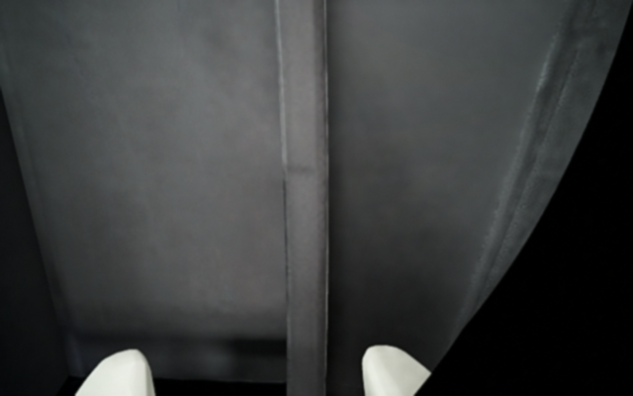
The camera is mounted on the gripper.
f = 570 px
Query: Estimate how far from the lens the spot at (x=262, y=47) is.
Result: 14.0 centimetres
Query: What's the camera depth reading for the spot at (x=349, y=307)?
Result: 17.3 centimetres
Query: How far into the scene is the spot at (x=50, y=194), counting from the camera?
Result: 16.0 centimetres
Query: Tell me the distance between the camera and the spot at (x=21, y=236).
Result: 15.7 centimetres
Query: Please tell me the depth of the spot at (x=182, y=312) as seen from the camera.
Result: 17.3 centimetres
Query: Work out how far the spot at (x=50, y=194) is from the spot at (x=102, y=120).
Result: 2.8 centimetres
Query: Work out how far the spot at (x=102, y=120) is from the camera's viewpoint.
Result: 15.0 centimetres
